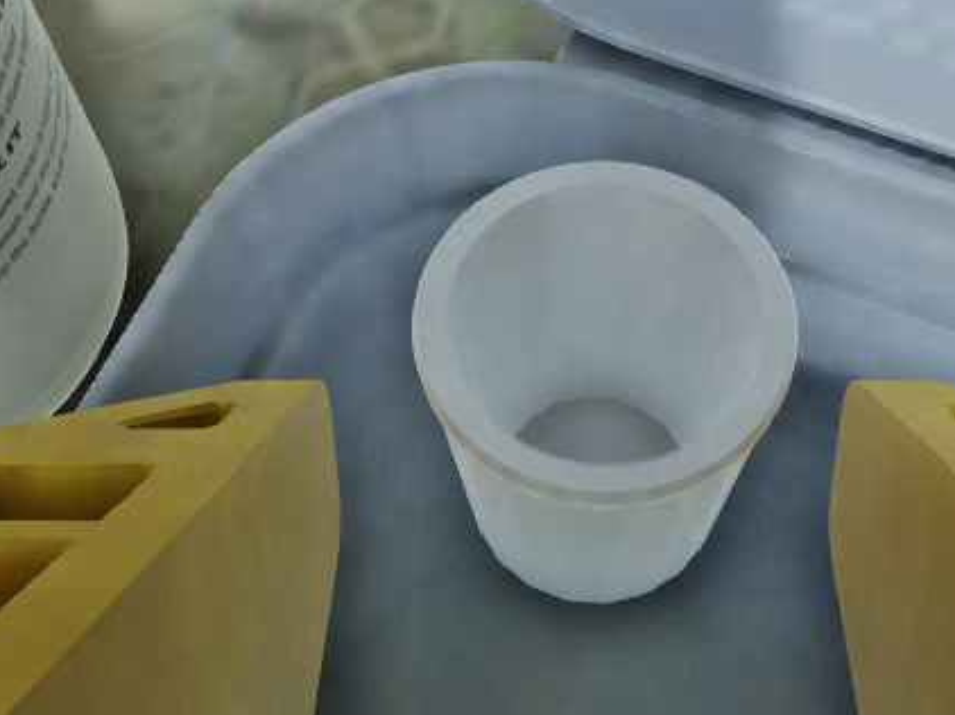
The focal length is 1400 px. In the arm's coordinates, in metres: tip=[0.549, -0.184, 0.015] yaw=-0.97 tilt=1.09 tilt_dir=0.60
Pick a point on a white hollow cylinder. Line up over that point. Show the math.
White hollow cylinder: pixel (566, 419)
Going straight down, the gripper lands at: (574, 542)
Error right in the image ~ 0.000 m
Error up in the image ~ 0.011 m
Image right, in the arm's axes = (cos(yaw), sin(yaw)) = (cos(-0.97), sin(-0.97)) = (0.565, -0.825)
Image up, in the arm's axes = (-sin(yaw), cos(yaw)) = (0.825, 0.565)
Move = error right * image right + error up * image up = 0.000 * (0.565, -0.825) + 0.011 * (0.825, 0.565) = (0.009, 0.006) m
Goal = tip + move = (0.549, -0.184) + (0.009, 0.006) = (0.558, -0.178) m
Distance to move = sqrt(0.009**2 + 0.006**2) = 0.011 m
Lined up before moving (within 0.02 m)? 0.011 < 0.02, so yes
